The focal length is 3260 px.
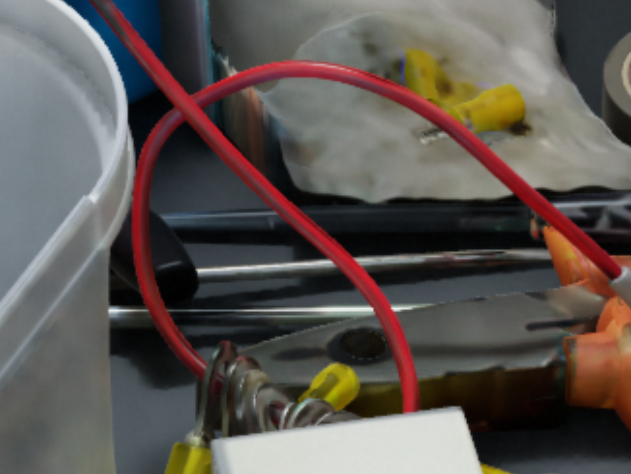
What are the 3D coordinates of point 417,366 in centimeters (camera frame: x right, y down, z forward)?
(2.2, 2.8, 69.4)

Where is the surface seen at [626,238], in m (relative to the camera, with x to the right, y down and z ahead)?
(0.072, 0.000, 0.754)

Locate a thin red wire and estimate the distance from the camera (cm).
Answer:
[335,387], 67.7 cm

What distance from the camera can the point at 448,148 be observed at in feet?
2.50

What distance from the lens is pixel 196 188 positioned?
0.78m

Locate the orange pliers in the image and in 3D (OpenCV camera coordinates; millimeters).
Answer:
(602, 366), at (61, 28, 695)

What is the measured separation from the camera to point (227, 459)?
59.8cm

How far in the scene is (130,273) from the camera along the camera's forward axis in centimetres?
72.3

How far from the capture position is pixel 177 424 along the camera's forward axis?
71.4 cm

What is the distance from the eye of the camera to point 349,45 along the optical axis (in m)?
0.78

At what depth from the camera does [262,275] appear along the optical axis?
2.444ft

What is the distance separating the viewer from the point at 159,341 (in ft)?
2.42
